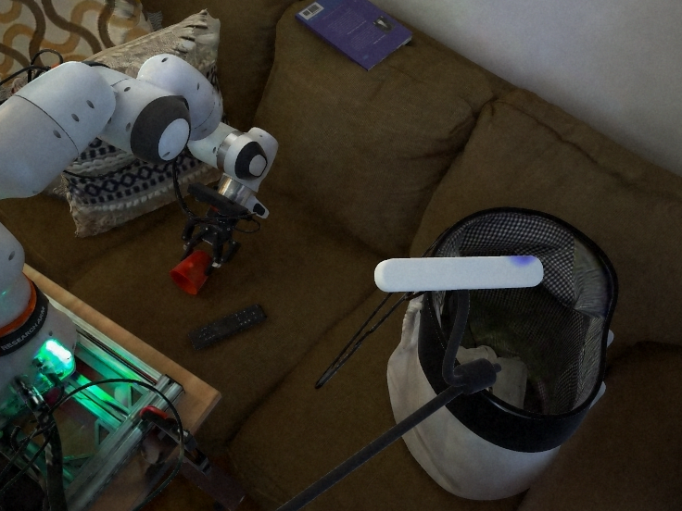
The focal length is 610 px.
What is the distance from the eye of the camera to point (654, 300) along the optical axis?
3.702 ft

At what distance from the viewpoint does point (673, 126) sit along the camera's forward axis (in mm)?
1259

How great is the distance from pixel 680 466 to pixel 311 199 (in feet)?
3.135

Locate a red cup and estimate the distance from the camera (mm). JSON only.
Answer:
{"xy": [195, 267], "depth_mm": 1391}

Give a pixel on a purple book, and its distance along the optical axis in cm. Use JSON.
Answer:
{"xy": [359, 43], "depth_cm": 138.6}

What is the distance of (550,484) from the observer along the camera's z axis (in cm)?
111.0

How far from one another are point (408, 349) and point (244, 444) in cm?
39.7

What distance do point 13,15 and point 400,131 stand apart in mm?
904

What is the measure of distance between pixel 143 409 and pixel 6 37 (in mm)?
954

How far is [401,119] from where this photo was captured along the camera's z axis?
1.323 metres

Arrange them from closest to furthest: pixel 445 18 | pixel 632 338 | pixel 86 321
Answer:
1. pixel 86 321
2. pixel 632 338
3. pixel 445 18

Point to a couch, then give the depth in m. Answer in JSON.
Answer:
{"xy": [339, 158], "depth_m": 1.421}

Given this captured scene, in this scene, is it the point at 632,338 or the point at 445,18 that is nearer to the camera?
the point at 632,338

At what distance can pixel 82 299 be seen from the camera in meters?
1.424

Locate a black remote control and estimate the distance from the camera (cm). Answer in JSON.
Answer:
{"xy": [244, 317], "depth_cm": 139.7}

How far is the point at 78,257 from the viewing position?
4.849ft

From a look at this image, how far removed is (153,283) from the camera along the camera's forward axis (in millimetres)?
1446

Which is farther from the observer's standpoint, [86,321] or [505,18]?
[505,18]

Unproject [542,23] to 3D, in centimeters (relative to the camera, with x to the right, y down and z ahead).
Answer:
(42.5, -48.9, 129.3)

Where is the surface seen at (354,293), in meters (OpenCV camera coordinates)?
(0.033, 0.093, 1.484)

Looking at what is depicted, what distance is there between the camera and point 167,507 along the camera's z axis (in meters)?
1.632
